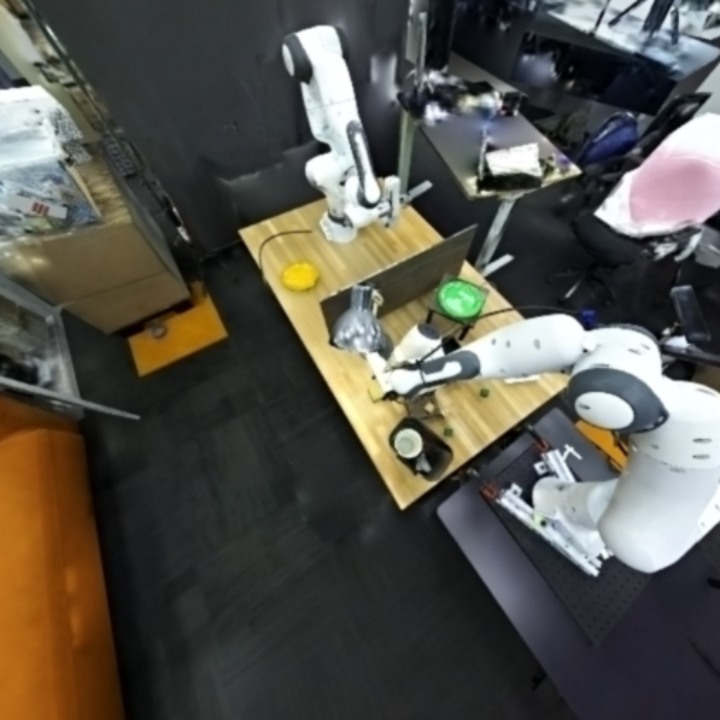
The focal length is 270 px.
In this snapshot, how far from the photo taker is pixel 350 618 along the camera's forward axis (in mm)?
1381

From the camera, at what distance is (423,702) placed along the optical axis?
124.6 centimetres

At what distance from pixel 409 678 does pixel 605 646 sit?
38.44 inches

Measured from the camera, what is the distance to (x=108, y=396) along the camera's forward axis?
1.921 m

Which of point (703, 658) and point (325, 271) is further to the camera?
point (325, 271)

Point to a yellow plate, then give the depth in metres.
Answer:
(294, 271), 1.337 metres

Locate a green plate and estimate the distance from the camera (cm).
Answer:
(455, 297), 106.7 cm

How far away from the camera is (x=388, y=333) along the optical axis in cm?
119.0

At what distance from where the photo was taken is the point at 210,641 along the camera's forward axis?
1.389 meters

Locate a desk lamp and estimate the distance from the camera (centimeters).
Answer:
(365, 341), 67.1 centimeters

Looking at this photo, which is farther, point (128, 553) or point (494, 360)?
point (128, 553)

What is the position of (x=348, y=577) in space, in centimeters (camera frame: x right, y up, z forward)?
(-3.7, -110.2, 144.6)

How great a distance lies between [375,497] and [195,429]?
118.9cm

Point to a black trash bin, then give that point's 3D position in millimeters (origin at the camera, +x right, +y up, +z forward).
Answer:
(435, 446), at (269, -286, 920)

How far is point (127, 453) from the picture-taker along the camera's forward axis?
1766 mm

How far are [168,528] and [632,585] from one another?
201.2 cm

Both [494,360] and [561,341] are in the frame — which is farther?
[494,360]

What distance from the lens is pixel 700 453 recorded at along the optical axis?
361mm

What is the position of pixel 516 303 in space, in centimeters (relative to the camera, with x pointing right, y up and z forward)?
(127.2, 47.3, 206.5)

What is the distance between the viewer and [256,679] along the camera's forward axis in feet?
4.341

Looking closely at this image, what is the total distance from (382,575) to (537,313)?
204.5 cm
